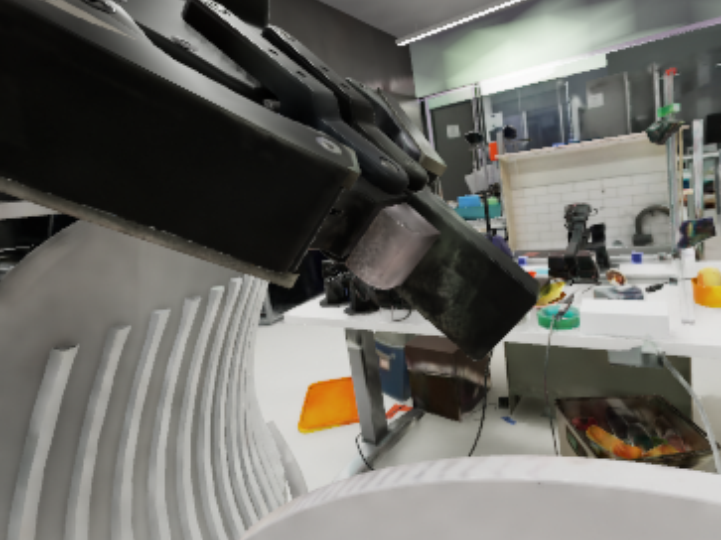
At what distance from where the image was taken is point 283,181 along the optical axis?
7.3cm

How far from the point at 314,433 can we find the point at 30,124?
1886 millimetres

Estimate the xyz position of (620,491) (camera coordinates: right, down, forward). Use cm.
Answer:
(6.0, 5.0, 8.9)

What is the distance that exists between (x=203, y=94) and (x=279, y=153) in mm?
14

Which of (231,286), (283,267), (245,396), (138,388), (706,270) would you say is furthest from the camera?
(706,270)

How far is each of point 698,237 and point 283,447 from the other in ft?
3.675

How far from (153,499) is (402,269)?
358 mm

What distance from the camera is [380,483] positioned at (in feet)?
0.402

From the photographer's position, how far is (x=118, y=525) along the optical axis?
0.329 m

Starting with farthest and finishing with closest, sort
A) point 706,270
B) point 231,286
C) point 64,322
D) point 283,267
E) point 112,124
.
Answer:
point 706,270 > point 231,286 > point 64,322 > point 283,267 > point 112,124

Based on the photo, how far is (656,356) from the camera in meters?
0.661

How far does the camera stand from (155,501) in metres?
0.354

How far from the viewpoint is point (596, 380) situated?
1.393 metres

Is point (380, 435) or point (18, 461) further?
point (380, 435)

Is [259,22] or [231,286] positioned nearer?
[259,22]

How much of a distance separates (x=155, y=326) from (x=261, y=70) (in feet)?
0.827

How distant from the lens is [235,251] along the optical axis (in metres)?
0.082

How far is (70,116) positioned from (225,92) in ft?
0.073

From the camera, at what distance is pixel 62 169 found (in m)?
0.070

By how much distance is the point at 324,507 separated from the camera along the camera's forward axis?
5.19 inches

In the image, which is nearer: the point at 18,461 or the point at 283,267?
the point at 283,267

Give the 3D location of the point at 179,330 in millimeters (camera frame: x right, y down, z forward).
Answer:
(-130, 43, 326)

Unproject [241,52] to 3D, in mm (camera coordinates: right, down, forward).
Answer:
(-26, -49, 92)
